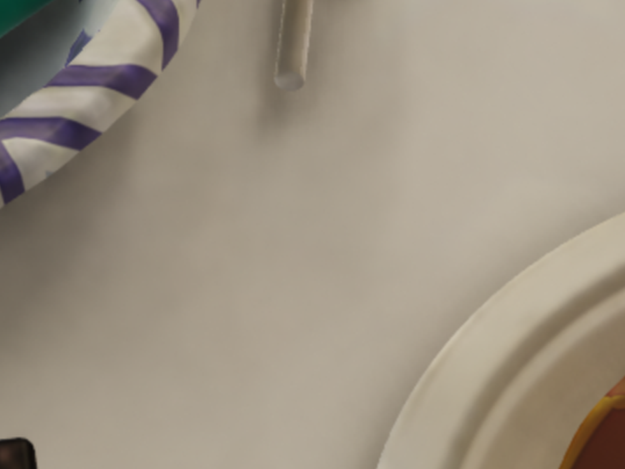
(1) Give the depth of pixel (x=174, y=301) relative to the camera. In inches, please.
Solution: I'd estimate 32.4in.
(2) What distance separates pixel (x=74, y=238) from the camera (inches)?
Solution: Maybe 32.8in.
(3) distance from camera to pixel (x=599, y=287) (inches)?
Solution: Roughly 31.6in.
